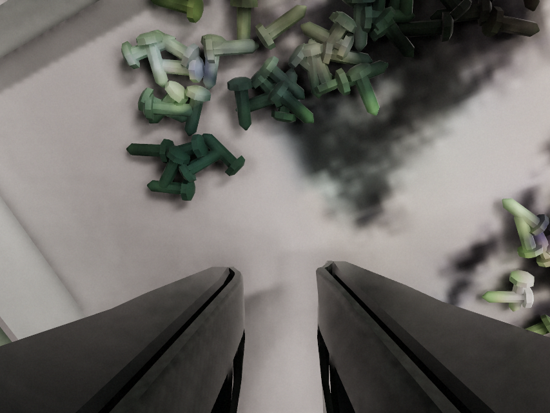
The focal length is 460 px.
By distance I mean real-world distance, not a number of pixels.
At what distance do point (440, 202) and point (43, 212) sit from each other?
83 millimetres

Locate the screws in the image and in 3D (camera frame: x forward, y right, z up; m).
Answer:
(285, 84), at (0.081, 0.002, 0.021)

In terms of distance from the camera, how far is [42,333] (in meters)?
0.037

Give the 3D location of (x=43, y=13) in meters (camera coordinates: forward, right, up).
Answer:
(0.078, -0.039, 0.032)

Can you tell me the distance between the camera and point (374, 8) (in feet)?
0.253

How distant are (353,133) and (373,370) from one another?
61 mm

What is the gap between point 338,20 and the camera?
0.251 feet

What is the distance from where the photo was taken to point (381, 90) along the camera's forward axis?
0.279 ft

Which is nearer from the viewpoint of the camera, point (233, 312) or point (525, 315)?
point (233, 312)

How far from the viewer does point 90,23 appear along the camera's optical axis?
0.278ft

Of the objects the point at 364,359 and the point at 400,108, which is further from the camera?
the point at 400,108

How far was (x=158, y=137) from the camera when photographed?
9.1 centimetres

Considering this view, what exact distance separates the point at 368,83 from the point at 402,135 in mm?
13

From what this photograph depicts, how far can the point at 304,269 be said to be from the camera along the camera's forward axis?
3.91 inches

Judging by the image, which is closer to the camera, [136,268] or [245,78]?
[245,78]

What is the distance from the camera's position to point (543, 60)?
0.267 feet

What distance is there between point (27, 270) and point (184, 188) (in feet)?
0.130

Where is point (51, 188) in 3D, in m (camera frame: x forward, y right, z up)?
(0.097, -0.046, 0.004)
